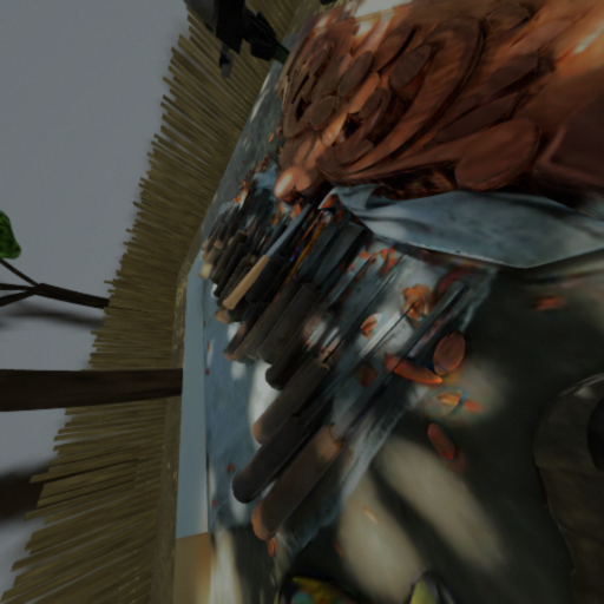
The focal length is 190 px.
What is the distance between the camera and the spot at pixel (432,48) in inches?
7.0 inches

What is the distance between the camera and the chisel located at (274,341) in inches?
10.3 inches

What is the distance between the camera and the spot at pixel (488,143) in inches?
5.1 inches

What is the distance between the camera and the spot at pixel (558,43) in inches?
4.8 inches

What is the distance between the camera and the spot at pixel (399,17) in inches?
9.0 inches

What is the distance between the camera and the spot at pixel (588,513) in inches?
3.3 inches

